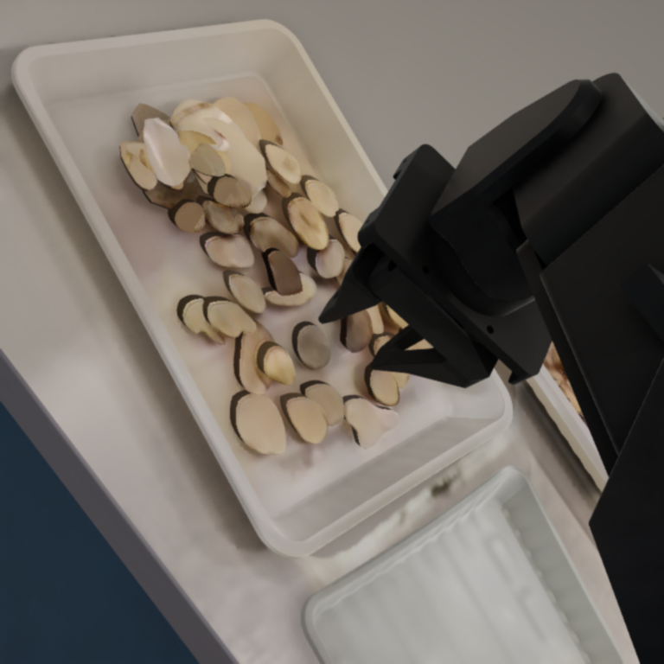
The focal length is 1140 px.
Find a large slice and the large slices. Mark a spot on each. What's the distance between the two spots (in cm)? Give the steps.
Large slice: at (316, 341), depth ≈ 59.7 cm
Large slices: at (171, 165), depth ≈ 57.6 cm
Gap across the image ≈ 11.5 cm
Depth gap = 59.7 − 57.6 = 2.1 cm
Distance = √(gap across the image² + depth gap²) = √(11.5² + 2.1²) = 11.7 cm
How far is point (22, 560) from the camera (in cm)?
126.5
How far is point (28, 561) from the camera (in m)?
1.268
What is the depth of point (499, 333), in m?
0.504
